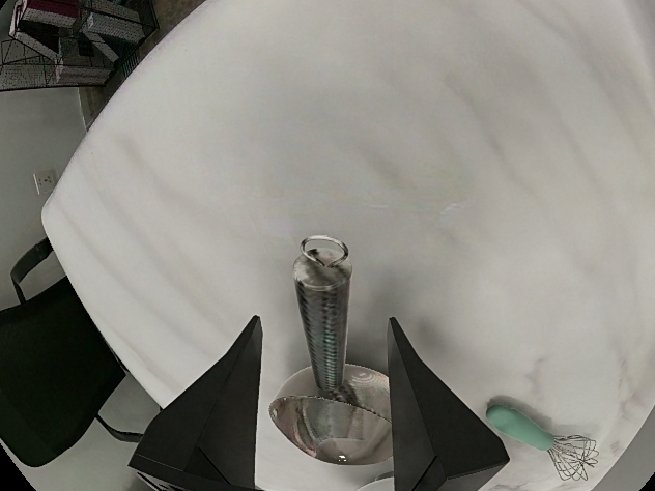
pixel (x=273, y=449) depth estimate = 27 centimetres
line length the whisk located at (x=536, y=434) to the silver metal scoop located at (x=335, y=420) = 19 centimetres
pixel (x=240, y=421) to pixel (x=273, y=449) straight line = 26 centimetres
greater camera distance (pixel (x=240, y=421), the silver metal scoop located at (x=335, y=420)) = the silver metal scoop located at (x=335, y=420)
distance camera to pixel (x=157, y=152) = 15 centimetres
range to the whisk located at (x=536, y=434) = 16 centimetres
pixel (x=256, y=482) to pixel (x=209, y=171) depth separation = 21 centimetres
